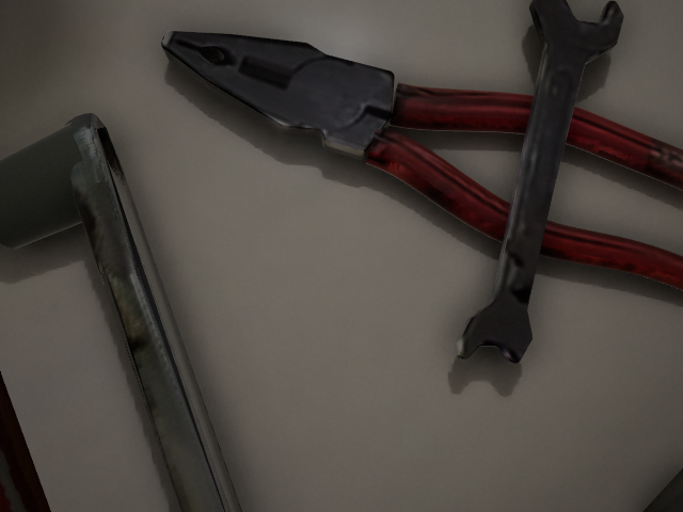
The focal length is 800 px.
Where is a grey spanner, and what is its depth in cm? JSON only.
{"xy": [507, 302], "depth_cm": 24.4}
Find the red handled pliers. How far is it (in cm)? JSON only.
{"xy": [301, 105], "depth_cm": 25.8}
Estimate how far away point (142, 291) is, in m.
0.234
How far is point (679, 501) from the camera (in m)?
0.233
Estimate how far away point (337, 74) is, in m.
0.262
